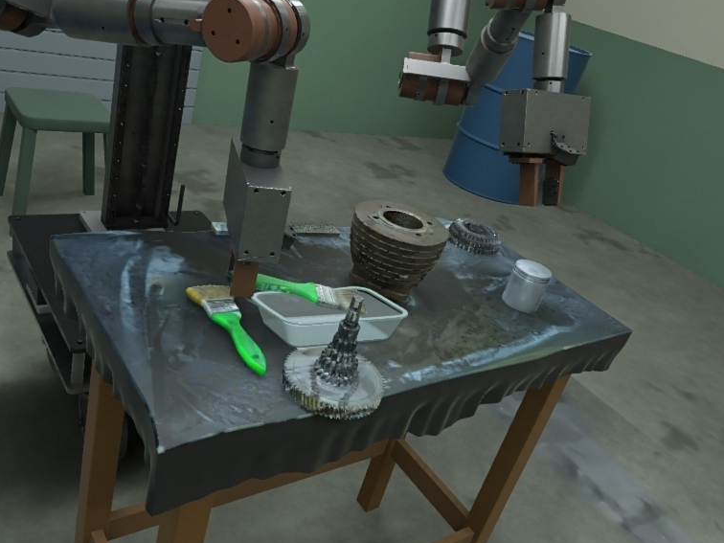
Prompt: Estimate the camera's range to the silver piston at (528, 293).
(A) 2.179 m
(B) 0.995 m
Response: (B) 0.995 m

Prompt: From the camera's viewpoint, is the green paintbrush at (268, 283) closer in than pixel (108, 202)?
(A) No
(B) Yes
Response: (B) Yes

Prompt: What is the direct line distance between the green paintbrush at (268, 283) and the silver piston at (528, 293)?
(A) 0.421 m
(B) 1.105 m
(C) 0.682 m
Response: (A) 0.421 m

Prompt: What's the z-distance of pixel (641, 416) from the camera?
(A) 1.107 m
(B) 2.194 m
Response: (B) 2.194 m

Prompt: Pixel (443, 505) closer than the brown metal cylinder at (383, 249)?
(A) Yes
(B) No
Response: (B) No

